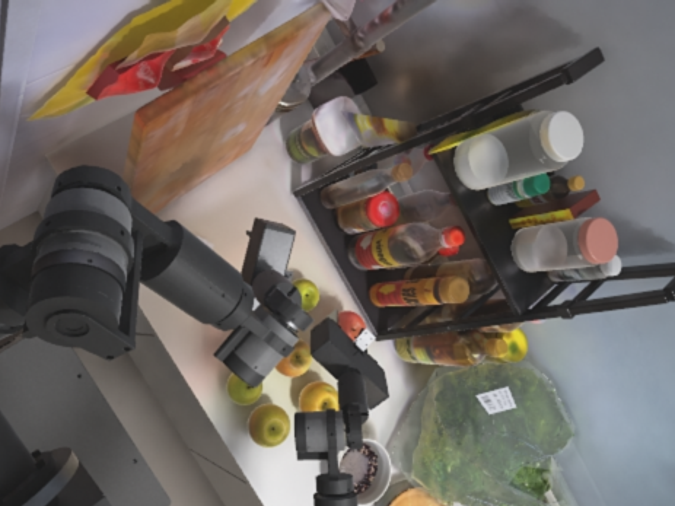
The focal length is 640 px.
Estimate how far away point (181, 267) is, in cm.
57.9
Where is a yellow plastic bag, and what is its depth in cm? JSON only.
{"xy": [171, 57], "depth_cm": 75.0}
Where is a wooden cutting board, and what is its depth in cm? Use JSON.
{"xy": [239, 111], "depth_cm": 94.3}
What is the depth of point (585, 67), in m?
0.836
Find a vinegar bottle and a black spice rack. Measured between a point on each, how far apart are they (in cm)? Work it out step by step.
Vinegar bottle: at (408, 250), depth ≈ 112.5 cm
Black spice rack: at (497, 239), depth ≈ 103.9 cm
Offset in the image plane ≈ 12.8 cm
Depth offset = 112.5 - 103.9 = 8.6 cm
Distance = √(offset in the image plane² + depth offset²) = √(12.8² + 8.6²) = 15.4 cm
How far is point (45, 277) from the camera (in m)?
0.452
